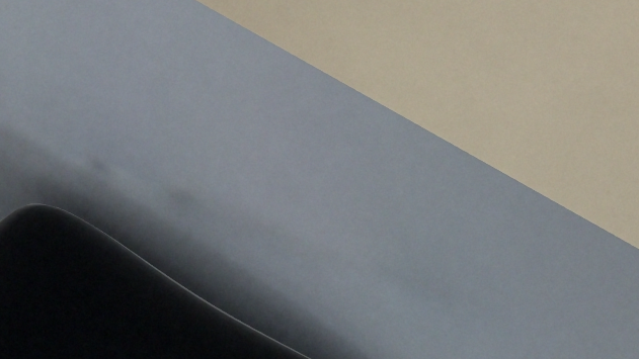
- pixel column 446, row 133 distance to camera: 43 inches
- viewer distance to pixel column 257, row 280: 48 inches
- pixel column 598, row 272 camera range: 43 inches
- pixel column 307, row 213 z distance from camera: 46 inches
